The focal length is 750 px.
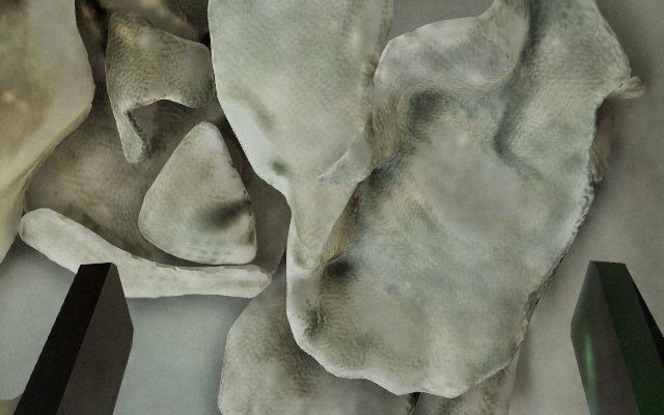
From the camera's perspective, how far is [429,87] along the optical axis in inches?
8.43

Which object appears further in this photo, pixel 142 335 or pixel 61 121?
pixel 142 335

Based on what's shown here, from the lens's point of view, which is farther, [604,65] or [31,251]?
[31,251]

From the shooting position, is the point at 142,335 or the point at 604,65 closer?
the point at 604,65

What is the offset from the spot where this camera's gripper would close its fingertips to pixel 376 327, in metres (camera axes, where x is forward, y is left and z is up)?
(0.060, -0.009, -0.026)

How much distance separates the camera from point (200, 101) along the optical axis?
211mm

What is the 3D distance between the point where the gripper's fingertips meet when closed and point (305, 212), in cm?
5.1

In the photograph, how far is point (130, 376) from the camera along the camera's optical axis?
20.9 centimetres

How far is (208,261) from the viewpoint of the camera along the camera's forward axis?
209 millimetres

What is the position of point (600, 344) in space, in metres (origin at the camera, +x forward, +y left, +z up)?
(0.128, -0.046, -0.024)

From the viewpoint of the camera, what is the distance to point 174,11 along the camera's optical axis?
0.740 feet

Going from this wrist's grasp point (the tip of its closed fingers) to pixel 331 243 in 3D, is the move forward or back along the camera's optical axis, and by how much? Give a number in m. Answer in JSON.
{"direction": "forward", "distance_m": 0.054}

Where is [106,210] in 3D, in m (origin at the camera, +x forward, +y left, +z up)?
(0.209, 0.063, -0.001)

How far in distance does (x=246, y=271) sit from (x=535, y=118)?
9.1 centimetres

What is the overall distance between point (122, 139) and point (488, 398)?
131mm

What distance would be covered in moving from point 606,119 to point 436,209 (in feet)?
0.180

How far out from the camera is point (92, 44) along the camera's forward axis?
215 millimetres

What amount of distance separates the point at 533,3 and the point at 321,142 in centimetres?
7.2

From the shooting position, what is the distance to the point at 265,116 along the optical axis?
200 mm

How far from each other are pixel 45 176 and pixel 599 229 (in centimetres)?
15.5

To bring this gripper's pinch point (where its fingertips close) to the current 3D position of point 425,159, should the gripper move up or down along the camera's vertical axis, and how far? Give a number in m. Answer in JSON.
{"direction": "up", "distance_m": 0.022}

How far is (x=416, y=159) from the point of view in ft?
0.704

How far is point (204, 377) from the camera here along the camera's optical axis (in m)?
0.215

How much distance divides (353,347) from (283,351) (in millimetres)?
21

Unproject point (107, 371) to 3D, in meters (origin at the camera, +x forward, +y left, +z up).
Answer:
(0.130, 0.039, -0.029)
